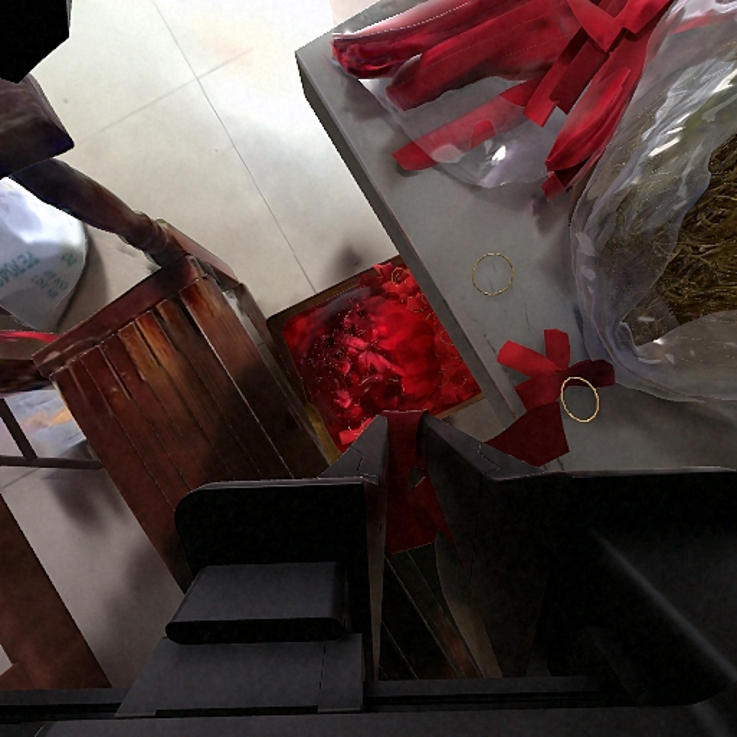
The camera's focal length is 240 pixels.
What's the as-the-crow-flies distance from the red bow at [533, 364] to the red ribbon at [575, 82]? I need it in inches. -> Around 7 inches.
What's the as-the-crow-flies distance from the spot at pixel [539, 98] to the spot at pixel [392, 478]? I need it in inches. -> Around 10 inches.
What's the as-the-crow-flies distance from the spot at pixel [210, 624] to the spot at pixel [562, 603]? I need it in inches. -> Around 2 inches.
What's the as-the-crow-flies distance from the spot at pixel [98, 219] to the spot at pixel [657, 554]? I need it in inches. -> Around 20 inches.
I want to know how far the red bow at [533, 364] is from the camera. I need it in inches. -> Depth: 7 inches.
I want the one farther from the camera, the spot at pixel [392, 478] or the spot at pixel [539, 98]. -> The spot at pixel [539, 98] is farther.
